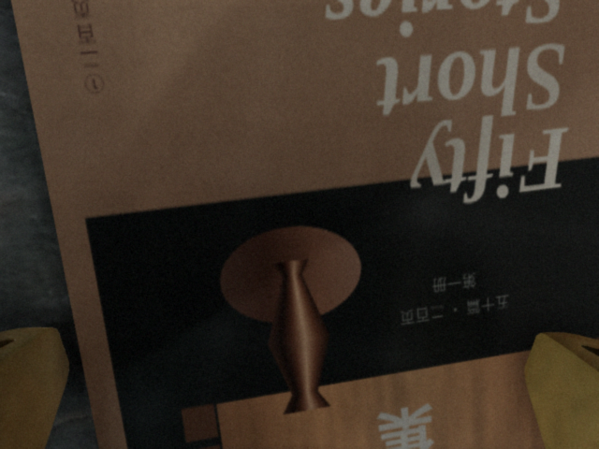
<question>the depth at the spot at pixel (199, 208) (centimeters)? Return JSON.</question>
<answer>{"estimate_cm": 9.5}</answer>
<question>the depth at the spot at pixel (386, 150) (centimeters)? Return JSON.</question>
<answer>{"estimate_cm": 9.9}</answer>
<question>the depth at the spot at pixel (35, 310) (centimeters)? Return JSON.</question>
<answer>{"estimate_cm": 10.9}</answer>
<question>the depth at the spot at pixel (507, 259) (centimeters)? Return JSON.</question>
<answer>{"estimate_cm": 10.7}</answer>
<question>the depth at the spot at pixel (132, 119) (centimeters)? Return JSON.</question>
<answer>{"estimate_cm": 9.1}</answer>
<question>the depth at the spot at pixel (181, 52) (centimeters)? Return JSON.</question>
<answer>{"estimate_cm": 9.0}</answer>
